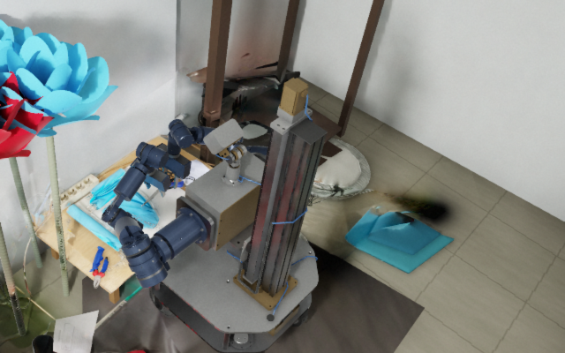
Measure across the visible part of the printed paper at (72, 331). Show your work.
Real size ~ 15.5 cm
Edge pixels: (54, 331), (94, 331)
Apparent size = 94 - 54 = 40 px
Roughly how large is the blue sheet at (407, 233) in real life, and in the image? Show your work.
Real size ~ 28.4 cm
Edge pixels: (376, 222), (430, 242)
Apparent size = sqrt((430 - 376)**2 + (242 - 222)**2) = 58 px
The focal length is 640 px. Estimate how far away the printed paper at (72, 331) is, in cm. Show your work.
Depth = focal length * real size / apparent size = 640 * 15.5 / 40 = 248.0 cm
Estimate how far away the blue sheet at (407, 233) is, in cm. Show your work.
Depth = focal length * real size / apparent size = 640 * 28.4 / 58 = 313.4 cm
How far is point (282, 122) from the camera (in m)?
1.830
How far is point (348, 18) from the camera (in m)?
3.578
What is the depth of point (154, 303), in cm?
268.6
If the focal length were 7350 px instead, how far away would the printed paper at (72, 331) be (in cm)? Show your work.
Depth = focal length * real size / apparent size = 7350 * 15.5 / 40 = 2848.1 cm
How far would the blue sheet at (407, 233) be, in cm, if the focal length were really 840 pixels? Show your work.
Depth = focal length * real size / apparent size = 840 * 28.4 / 58 = 411.3 cm
